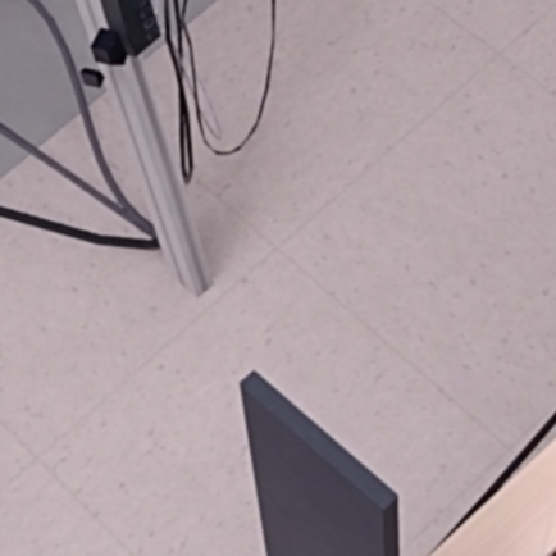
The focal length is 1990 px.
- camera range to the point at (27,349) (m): 1.9
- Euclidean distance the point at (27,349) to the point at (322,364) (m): 0.3
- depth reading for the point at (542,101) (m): 1.9
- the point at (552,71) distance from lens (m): 2.0
